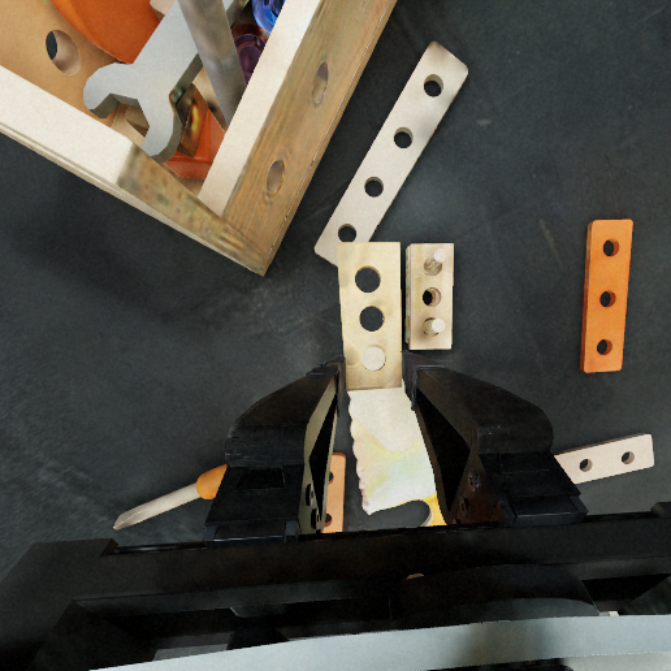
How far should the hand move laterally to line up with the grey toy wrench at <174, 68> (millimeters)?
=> 88mm to the left
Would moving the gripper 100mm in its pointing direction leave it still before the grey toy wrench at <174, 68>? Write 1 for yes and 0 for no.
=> 0
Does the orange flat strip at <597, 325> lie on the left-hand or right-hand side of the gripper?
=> right
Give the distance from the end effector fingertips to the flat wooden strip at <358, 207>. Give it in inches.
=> 4.5in
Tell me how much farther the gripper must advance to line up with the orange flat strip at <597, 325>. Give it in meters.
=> 0.060m
